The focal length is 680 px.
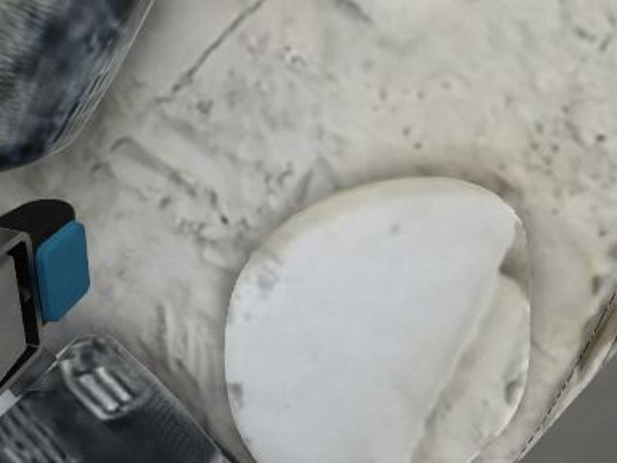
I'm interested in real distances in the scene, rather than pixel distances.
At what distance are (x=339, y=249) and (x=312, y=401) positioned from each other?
0.250ft

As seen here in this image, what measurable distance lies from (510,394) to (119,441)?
0.162 meters

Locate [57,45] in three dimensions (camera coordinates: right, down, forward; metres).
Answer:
(-0.078, -0.057, 0.209)

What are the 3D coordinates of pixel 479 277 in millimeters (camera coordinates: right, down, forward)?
(69, 18, 276)

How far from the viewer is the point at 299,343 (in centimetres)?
29.5

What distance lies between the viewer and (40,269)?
0.527 ft

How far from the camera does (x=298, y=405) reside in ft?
1.011

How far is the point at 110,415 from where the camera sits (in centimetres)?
27.3

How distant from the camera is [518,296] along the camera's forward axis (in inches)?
10.84

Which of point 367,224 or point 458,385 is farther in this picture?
point 458,385

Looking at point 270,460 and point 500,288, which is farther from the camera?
point 270,460

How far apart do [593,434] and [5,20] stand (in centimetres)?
19.9

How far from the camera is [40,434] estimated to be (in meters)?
0.268

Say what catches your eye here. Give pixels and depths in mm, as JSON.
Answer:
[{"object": "white round disc", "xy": [362, 331], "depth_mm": 289}]

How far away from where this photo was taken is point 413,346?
291 mm

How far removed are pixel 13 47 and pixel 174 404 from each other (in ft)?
0.553

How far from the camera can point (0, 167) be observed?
0.232m

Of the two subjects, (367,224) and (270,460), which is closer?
(367,224)
